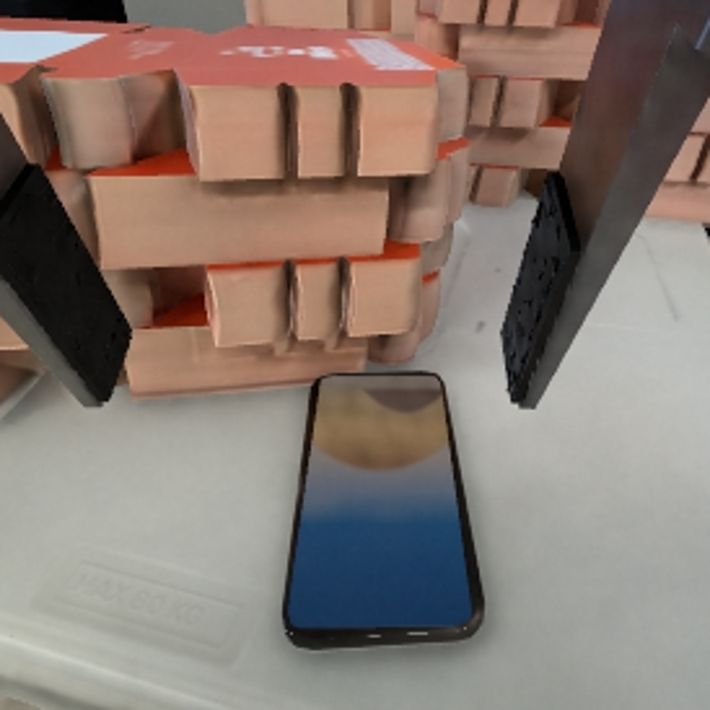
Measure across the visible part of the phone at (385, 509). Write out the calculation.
Physical size ≈ 8.3 cm
Endpoints: (293, 515), (466, 504)
Size in pixels = √((466 − 293)² + (515 − 504)²) = 173 px
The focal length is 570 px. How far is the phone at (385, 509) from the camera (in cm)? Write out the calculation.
Depth = focal length × physical size ÷ size in pixels = 570 × 8.3 ÷ 173 = 27.3 cm
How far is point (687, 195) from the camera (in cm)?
58.3
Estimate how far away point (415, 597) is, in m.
0.236
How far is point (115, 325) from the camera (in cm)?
13.8
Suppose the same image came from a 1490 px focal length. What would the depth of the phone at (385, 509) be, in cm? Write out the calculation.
Depth = focal length × physical size ÷ size in pixels = 1490 × 8.3 ÷ 173 = 71.5 cm
